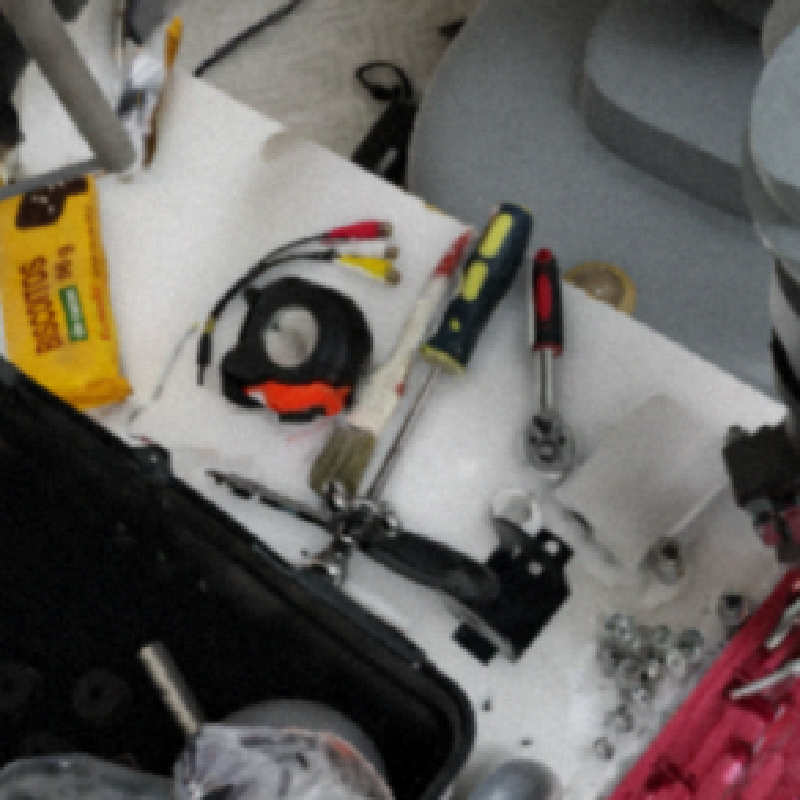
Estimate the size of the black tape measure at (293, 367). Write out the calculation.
Real span ~ 8.8 cm
Edge pixels: (276, 421), (320, 284)
Span in pixels = sqrt((320 - 276)**2 + (421 - 284)**2) = 144 px
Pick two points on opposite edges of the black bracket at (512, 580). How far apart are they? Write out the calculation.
Real span ~ 8.2 cm
Edge pixels: (460, 645), (552, 531)
Span in pixels = sqrt((552 - 460)**2 + (645 - 531)**2) = 146 px
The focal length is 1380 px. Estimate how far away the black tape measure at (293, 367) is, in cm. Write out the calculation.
Depth = focal length * real span / span in pixels = 1380 * 8.8 / 144 = 84.3 cm
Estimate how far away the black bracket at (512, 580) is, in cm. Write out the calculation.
Depth = focal length * real span / span in pixels = 1380 * 8.2 / 146 = 77.5 cm
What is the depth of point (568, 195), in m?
1.115
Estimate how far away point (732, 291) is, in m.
1.057
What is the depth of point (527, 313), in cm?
83.1
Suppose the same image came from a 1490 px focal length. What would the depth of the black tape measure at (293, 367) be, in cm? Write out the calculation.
Depth = focal length * real span / span in pixels = 1490 * 8.8 / 144 = 91.1 cm
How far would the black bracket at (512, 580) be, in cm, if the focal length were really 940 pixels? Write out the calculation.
Depth = focal length * real span / span in pixels = 940 * 8.2 / 146 = 52.8 cm
